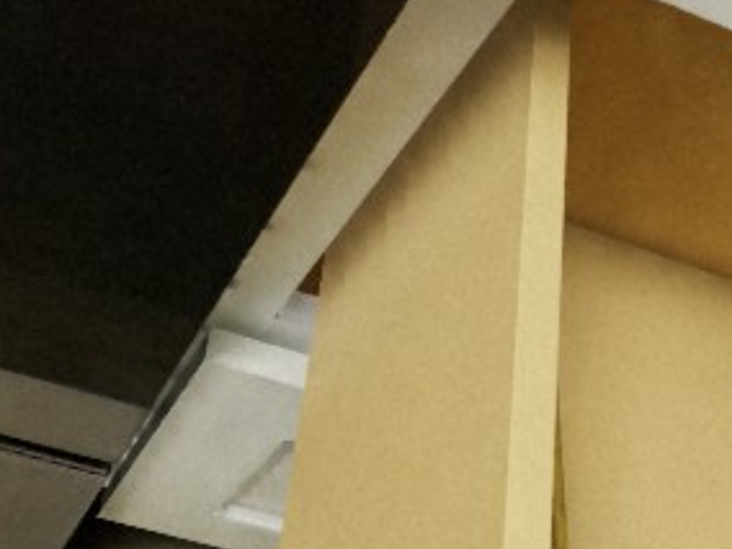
> Could you work out the distance between point column 382, row 217 and point column 109, row 493?
[a] 3877 mm [b] 819 mm [c] 1782 mm [d] 377 mm
[d]
> Which has the larger distance to the camera, point column 382, row 217 or point column 109, row 493?
[a] point column 109, row 493 [b] point column 382, row 217
[a]
> Checking: how far is point column 447, row 449 from my camera right now?
[a] 343 mm [b] 717 mm
[a]
> Please identify which of point column 728, row 143 and point column 282, row 148 is nearest the camera.
[a] point column 728, row 143 [b] point column 282, row 148
[b]
